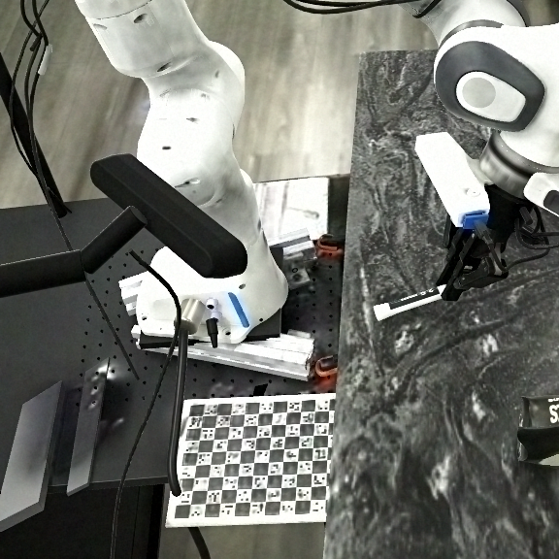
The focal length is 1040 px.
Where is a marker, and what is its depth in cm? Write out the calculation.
Position in the image: (429, 294)
Endpoints: (375, 313), (441, 293)
Size in pixels = √((441 − 375)² + (313 − 293)²) = 69 px
True size ≈ 8.3 cm
Depth = focal length × true size ÷ size in pixels = 1040 × 8.3 ÷ 69 = 125.1 cm
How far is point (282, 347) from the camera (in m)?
1.508
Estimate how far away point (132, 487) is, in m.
2.027
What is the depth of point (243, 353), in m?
1.492
